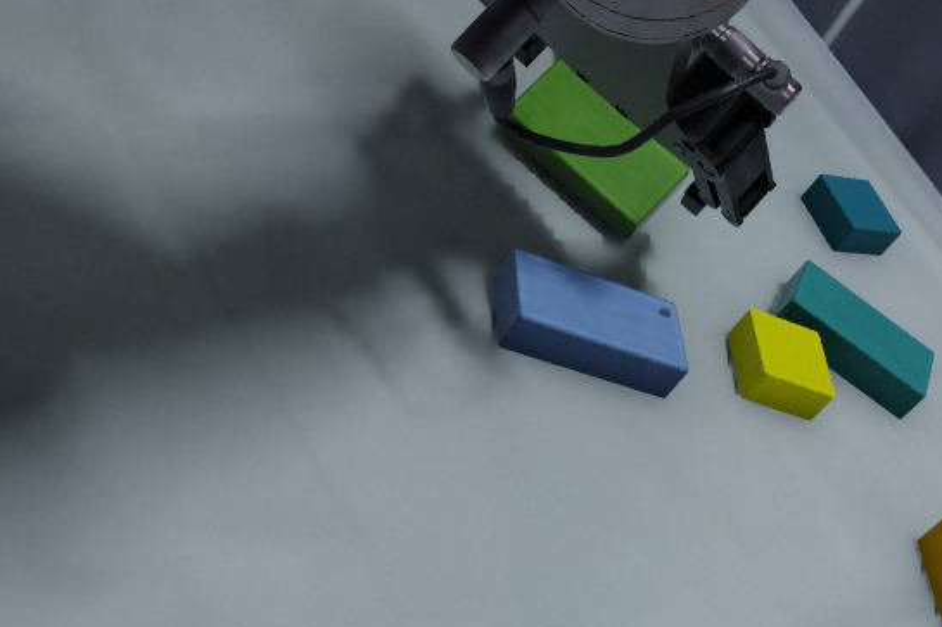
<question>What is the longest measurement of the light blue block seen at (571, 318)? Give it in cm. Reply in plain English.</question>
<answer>The span of the light blue block seen at (571, 318) along its longest direction is 6.3 cm.</answer>
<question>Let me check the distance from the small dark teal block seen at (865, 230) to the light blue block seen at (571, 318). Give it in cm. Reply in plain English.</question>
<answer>The distance separating the small dark teal block seen at (865, 230) and the light blue block seen at (571, 318) is roughly 18.2 cm.</answer>
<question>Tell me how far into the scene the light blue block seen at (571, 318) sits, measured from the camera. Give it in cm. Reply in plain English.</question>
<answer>From where the picture was taken, the light blue block seen at (571, 318) is about 43.2 cm away.</answer>
